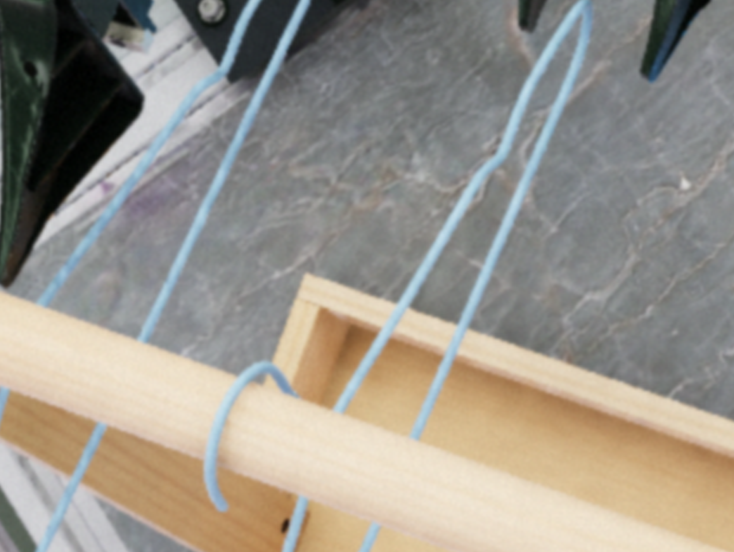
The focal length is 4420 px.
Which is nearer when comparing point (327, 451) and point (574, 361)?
point (327, 451)

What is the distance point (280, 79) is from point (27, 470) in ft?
0.738

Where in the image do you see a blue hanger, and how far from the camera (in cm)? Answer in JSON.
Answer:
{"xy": [503, 152], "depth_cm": 159.0}

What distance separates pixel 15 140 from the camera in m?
1.479

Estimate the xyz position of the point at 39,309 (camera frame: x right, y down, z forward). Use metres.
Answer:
(-0.107, 0.011, 1.445)

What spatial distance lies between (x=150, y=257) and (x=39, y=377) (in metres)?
0.609

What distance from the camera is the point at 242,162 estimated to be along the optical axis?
203.7 cm

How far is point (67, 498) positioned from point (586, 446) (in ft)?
1.261

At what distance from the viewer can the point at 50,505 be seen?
2.086 meters

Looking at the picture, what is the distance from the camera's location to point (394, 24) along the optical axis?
2.028 metres

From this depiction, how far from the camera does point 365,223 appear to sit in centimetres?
201.5

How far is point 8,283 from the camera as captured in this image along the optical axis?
1510 mm

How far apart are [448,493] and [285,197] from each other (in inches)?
25.72

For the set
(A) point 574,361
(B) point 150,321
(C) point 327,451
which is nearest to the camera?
(C) point 327,451

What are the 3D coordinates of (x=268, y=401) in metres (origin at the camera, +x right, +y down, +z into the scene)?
(-0.031, 0.040, 1.413)

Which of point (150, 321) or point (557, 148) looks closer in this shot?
point (150, 321)

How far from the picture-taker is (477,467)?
1.393 metres

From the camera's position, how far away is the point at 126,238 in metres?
2.047
